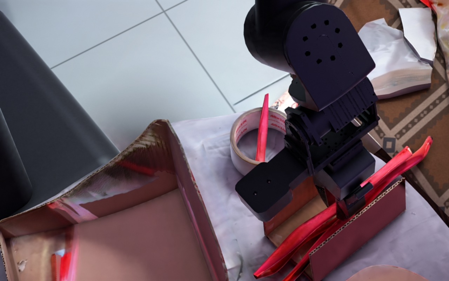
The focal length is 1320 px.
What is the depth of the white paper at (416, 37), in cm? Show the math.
Real size ~ 4.3 cm
Edge pixels: (405, 40), (435, 33)
Size in the image = sqrt((435 - 405)**2 + (40 - 33)**2) = 31 px
Distance from the camera = focal length * real size / size in the image = 1320 * 4.3 / 31 = 183.1 cm
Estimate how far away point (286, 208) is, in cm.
162.0
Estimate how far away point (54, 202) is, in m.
1.635
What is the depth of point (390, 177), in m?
1.648
